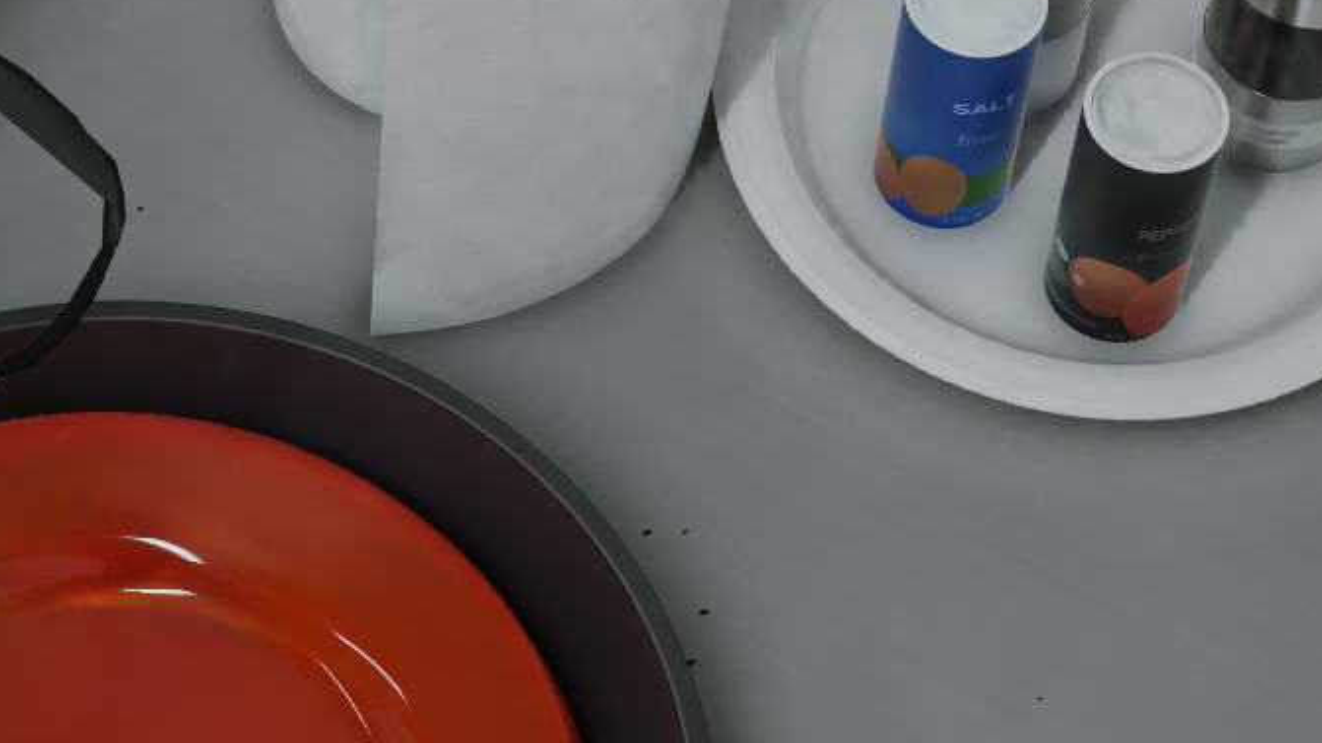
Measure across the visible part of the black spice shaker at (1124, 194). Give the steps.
Real size ≈ 4.0 cm
Edge pixels: (1066, 178), (1203, 216)
Size in pixels = √((1203 − 1066)² + (216 − 178)²) = 142 px
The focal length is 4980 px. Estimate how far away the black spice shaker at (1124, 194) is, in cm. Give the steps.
Depth = focal length × real size / size in pixels = 4980 × 4.0 / 142 = 140.3 cm
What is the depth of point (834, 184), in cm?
147.7
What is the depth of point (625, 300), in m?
1.452
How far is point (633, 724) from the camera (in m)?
1.335
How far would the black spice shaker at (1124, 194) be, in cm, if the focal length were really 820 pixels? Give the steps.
Depth = focal length × real size / size in pixels = 820 × 4.0 / 142 = 23.1 cm
